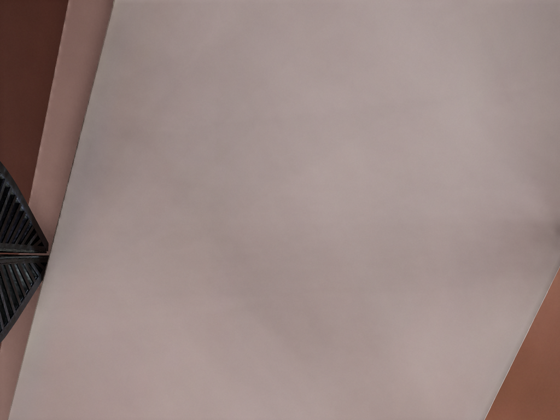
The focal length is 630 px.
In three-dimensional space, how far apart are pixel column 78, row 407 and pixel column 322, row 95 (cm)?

12.1 cm

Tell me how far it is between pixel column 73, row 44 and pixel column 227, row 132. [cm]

6.1 cm

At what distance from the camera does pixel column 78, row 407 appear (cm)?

19.7 cm

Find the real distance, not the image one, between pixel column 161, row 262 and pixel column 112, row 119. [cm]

4.3 cm

